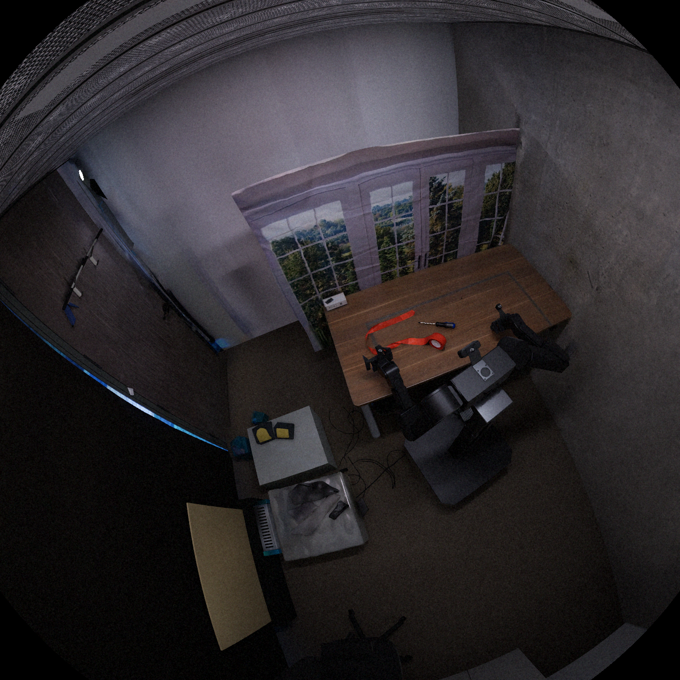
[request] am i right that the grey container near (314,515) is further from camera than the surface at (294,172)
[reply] Yes
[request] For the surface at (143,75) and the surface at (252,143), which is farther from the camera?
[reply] Looks like the surface at (252,143).
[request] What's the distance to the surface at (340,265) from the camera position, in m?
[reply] The camera is 1.64 metres from the surface at (340,265).
